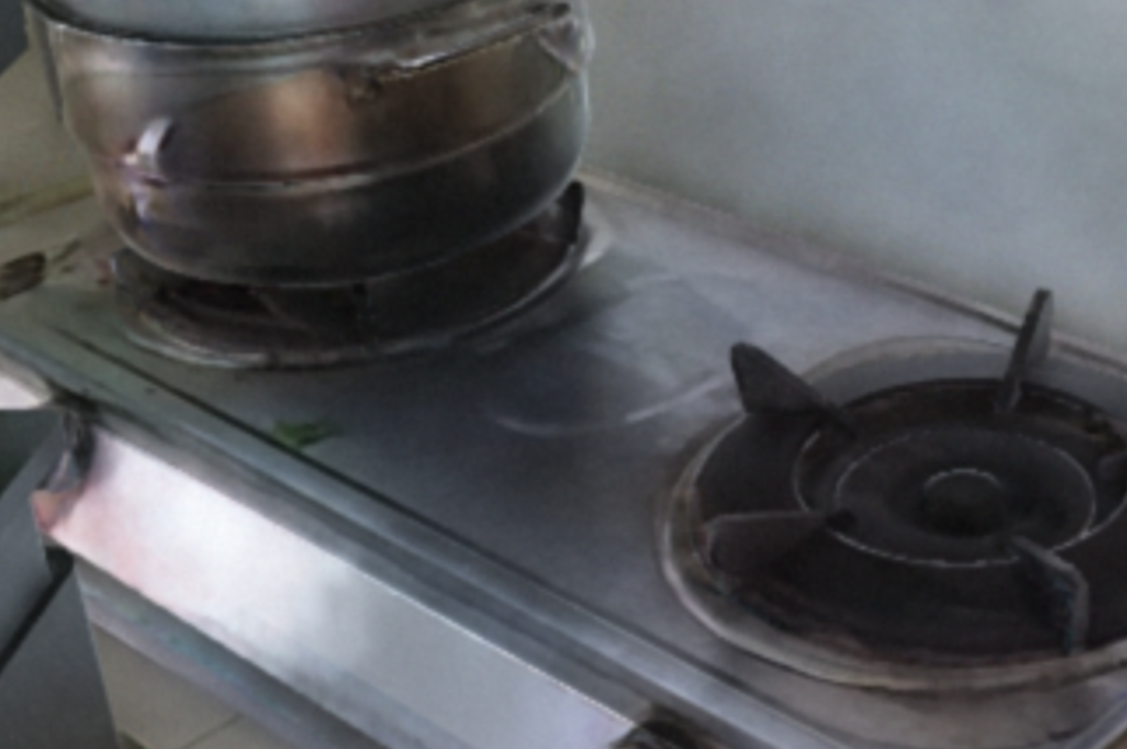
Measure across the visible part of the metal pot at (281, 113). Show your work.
True size ~ 26.1 cm
Edge pixels: (63, 115), (587, 105)
Size in pixels = sqrt((587 - 63)**2 + (115 - 105)**2) = 524 px
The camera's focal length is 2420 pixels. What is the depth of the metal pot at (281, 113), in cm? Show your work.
Depth = focal length * true size / size in pixels = 2420 * 26.1 / 524 = 120.5 cm
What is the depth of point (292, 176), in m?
1.141
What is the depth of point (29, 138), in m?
1.760
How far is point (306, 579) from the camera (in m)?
1.080
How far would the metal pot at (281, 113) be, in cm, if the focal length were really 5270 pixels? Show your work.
Depth = focal length * true size / size in pixels = 5270 * 26.1 / 524 = 262.5 cm
